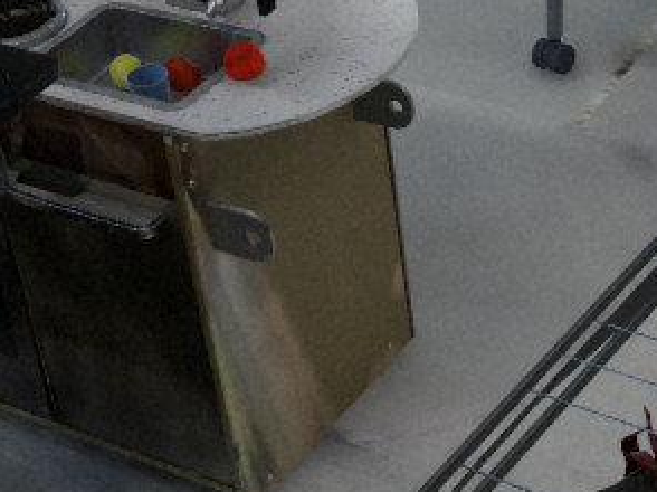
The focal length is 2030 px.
How far do you reckon the point at (439, 434) is from the cabinet door seen at (99, 332)?
[a] 45 centimeters
[b] 26 centimeters
[c] 15 centimeters
=> [a]
At what distance from the camera does the point at (316, 229) appear?
[a] 249 centimeters
[b] 494 centimeters
=> [a]
How far does the point at (316, 229) sit from the point at (240, 405)?
[a] 100 centimeters
[b] 38 centimeters
[c] 62 centimeters
[d] 24 centimeters
=> [d]
Work out how far the cabinet door seen at (99, 332) is from the camera's viewpoint.
[a] 34 centimeters
[b] 66 centimeters
[c] 128 centimeters
[d] 249 centimeters
=> [d]
Would you say the point at (240, 405) or the point at (564, 155) is farther from the camera?
[a] the point at (240, 405)
[b] the point at (564, 155)
=> [b]
Let me know the depth of the point at (298, 381).
[a] 254 centimeters
[b] 128 centimeters
[c] 33 centimeters
[d] 64 centimeters
=> [a]
